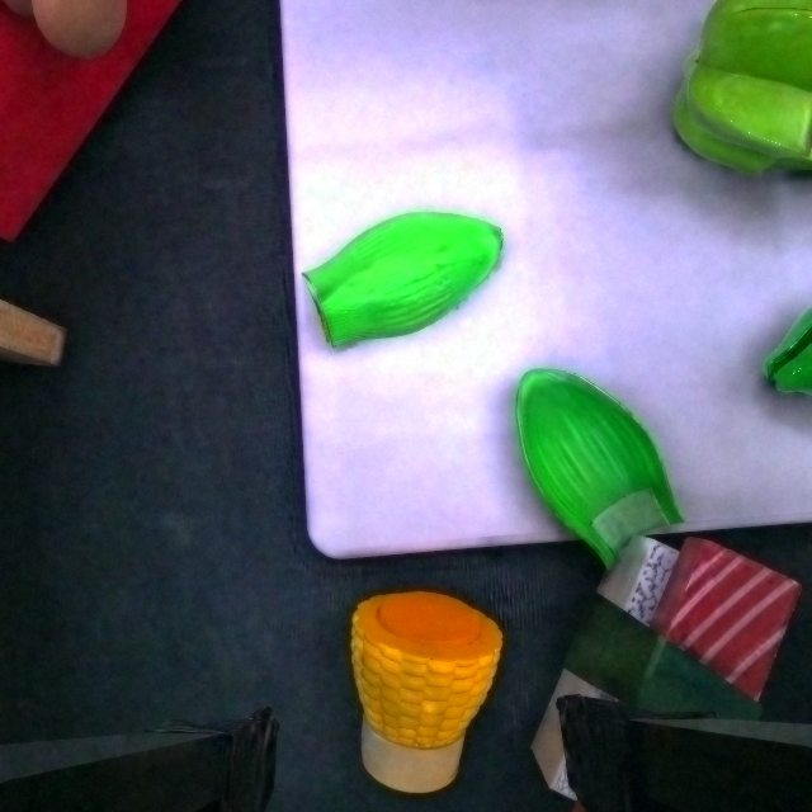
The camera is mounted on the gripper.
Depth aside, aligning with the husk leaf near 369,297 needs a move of 1 cm to the left and 9 cm up.
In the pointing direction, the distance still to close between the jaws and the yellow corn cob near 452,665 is 3 cm.
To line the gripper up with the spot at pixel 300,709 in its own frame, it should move 3 cm to the left and 3 cm down.
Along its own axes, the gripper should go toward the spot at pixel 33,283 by 12 cm to the left and 10 cm up.
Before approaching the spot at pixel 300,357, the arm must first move 3 cm to the left and 7 cm up.
